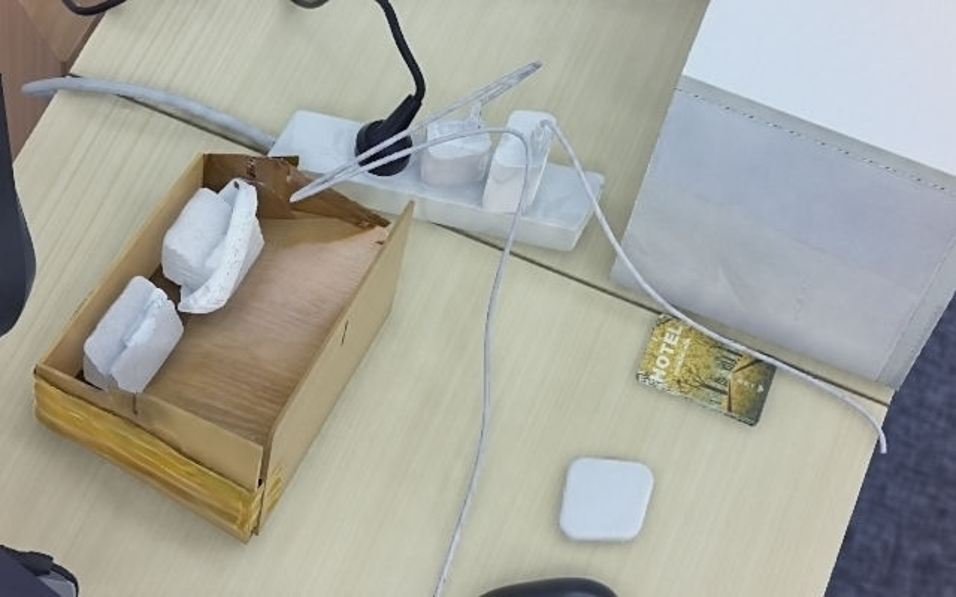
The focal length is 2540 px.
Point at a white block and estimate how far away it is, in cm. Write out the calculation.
Location: (206, 273)
Edges: (180, 292), (250, 185)
Span in pixels = √((250 − 180)² + (292 − 185)²) = 128 px
True span ≈ 8.3 cm
Distance = focal length × true span ÷ span in pixels = 2540 × 8.3 ÷ 128 = 164.7 cm
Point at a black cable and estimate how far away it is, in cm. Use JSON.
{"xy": [402, 41], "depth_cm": 166.5}
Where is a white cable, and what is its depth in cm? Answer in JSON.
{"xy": [519, 76], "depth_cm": 167.1}
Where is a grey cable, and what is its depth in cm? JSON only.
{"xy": [53, 85], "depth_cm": 173.3}
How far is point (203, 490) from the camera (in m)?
1.54
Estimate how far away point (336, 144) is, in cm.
170.6
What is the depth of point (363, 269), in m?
1.61
